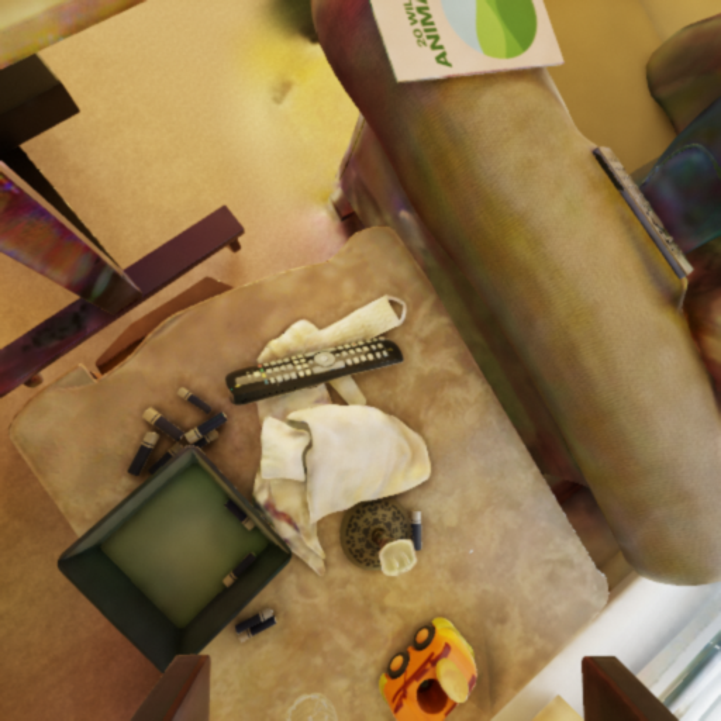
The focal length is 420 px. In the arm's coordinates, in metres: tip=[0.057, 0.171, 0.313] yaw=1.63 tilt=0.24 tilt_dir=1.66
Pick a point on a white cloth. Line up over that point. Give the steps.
White cloth: pixel (386, 456)
Going straight down, the gripper lands at: (288, 458)
Offset right in the image ≈ 0.125 m
Offset up in the image ≈ -0.008 m
Image right, in the arm's axes = (cos(yaw), sin(yaw)) = (cos(1.63), sin(1.63)) = (-0.059, 0.998)
Image up, in the arm's axes = (-sin(yaw), cos(yaw)) = (-0.998, -0.059)
Move = offset right × image right + offset up × image up = 0.125 × (-0.059, 0.998) + (-0.008) × (-0.998, -0.059) = (0.001, 0.125) m
Goal = tip + move = (0.057, 0.171) + (0.001, 0.125) = (0.058, 0.296) m
Distance to move = √(0.001² + 0.125²) = 0.125 m
Lined up before moving (within 0.02 m)? 0.125 ≥ 0.02, so no
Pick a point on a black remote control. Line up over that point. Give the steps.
Black remote control: pixel (379, 356)
Going straight down, the gripper lands at: (288, 458)
Offset right in the image ≈ 0.113 m
Offset up in the image ≈ 0.117 m
Image right, in the arm's axes = (cos(yaw), sin(yaw)) = (cos(1.63), sin(1.63)) = (-0.059, 0.998)
Image up, in the arm's axes = (-sin(yaw), cos(yaw)) = (-0.998, -0.059)
Move = offset right × image right + offset up × image up = 0.113 × (-0.059, 0.998) + 0.117 × (-0.998, -0.059) = (-0.123, 0.106) m
Goal = tip + move = (0.057, 0.171) + (-0.123, 0.106) = (-0.066, 0.277) m
Distance to move = √((-0.123)² + 0.106²) = 0.162 m
Lined up before moving (within 0.02 m)? 0.162 ≥ 0.02, so no
